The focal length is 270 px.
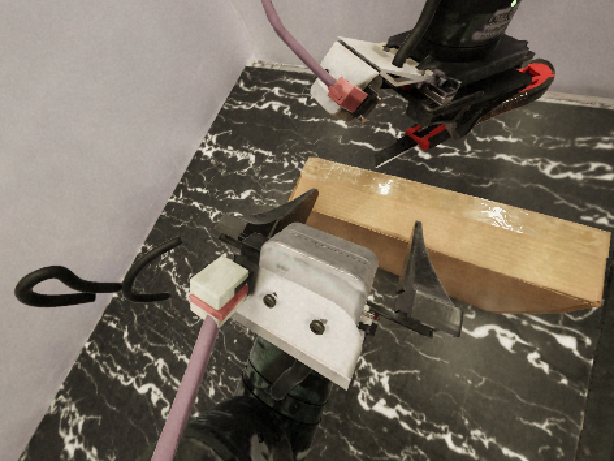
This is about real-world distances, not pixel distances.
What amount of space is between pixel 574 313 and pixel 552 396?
0.104 meters

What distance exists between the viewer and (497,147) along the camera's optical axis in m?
0.470

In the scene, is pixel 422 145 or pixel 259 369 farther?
pixel 422 145

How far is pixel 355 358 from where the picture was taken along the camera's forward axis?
0.102 metres

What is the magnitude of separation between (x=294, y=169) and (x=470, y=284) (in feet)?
1.099

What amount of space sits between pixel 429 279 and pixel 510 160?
395mm

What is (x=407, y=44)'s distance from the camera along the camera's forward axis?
0.592 ft

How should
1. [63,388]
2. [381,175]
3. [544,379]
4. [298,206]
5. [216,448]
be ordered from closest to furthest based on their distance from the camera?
[216,448] < [298,206] < [381,175] < [544,379] < [63,388]

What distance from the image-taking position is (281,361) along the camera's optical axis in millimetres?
167

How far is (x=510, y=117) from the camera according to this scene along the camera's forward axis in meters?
0.479

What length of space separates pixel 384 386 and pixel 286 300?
37.6cm

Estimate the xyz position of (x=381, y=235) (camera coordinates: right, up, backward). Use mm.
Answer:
(72, -2, -287)

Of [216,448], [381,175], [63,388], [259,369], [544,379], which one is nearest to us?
[216,448]

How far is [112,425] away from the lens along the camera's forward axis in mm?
459

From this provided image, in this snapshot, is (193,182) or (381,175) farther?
(193,182)

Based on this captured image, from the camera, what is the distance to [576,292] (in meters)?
0.244

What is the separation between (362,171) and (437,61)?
0.119 metres

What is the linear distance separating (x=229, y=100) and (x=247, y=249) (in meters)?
0.616

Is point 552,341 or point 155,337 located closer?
point 552,341

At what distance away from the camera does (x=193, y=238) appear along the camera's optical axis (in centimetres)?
52.5

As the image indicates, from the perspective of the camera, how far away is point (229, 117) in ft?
1.940

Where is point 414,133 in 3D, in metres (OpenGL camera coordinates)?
(0.115, 0.110, -0.306)

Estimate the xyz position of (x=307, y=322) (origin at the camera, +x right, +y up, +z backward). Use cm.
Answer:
(-0.1, -3.3, -10.5)
